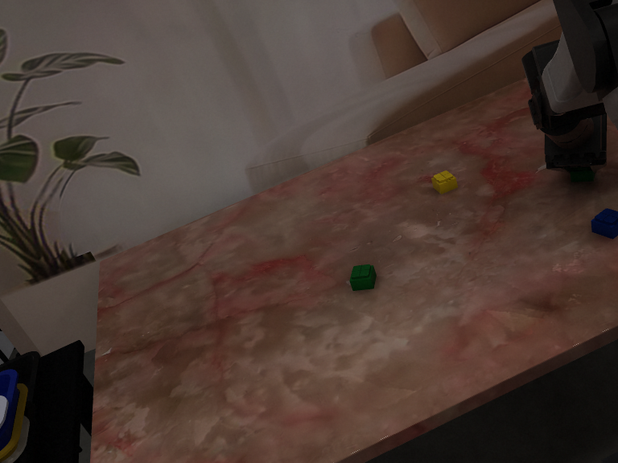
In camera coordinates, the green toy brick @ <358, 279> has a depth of 857 mm.
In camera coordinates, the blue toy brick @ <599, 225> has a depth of 792 mm.
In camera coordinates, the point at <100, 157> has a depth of 1155 mm.
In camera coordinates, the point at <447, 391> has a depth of 663 mm.
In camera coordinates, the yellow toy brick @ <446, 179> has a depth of 1009 mm.
